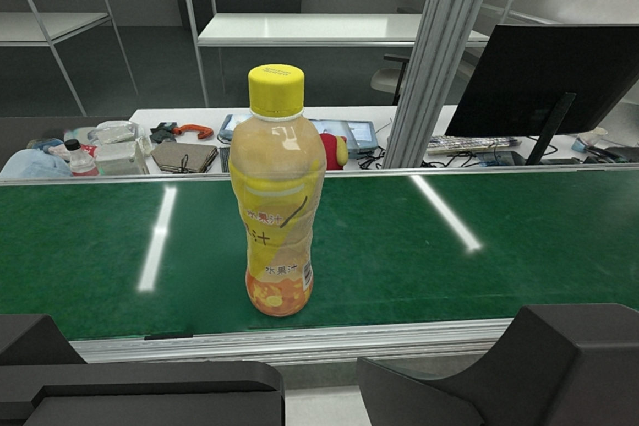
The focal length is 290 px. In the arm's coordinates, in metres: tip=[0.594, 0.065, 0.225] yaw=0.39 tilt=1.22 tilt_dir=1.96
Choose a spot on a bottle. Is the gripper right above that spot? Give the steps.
Bottle: pixel (280, 147)
Where the gripper would land: below the image
Offset right in the image: about -0.002 m
Offset up in the image: about 0.094 m
Image right, in the arm's axes = (cos(yaw), sin(yaw)) = (cos(0.39), sin(0.39)) = (0.925, 0.380)
Image up, in the arm's axes = (-sin(yaw), cos(yaw)) = (-0.380, 0.925)
Move = offset right * image right + offset up * image up = -0.002 * (0.925, 0.380) + 0.094 * (-0.380, 0.925) = (-0.038, 0.086) m
Goal = tip + move = (0.594, 0.065) + (-0.038, 0.086) = (0.556, 0.151) m
Length of the move = sqrt((-0.038)^2 + 0.086^2) = 0.094 m
Lined up (within 0.02 m)? 0.094 >= 0.02, so no
